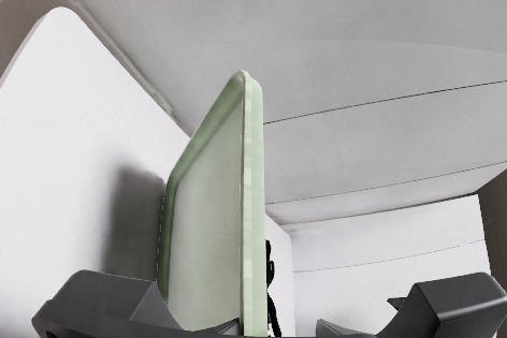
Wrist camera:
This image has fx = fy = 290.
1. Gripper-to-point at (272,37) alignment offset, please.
left 1.1 cm, then up 16.8 cm
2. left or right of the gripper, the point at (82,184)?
left
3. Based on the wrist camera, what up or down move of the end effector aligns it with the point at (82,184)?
up 2.7 cm
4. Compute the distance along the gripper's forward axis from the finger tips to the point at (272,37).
27.3 cm
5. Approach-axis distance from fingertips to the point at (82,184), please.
11.7 cm
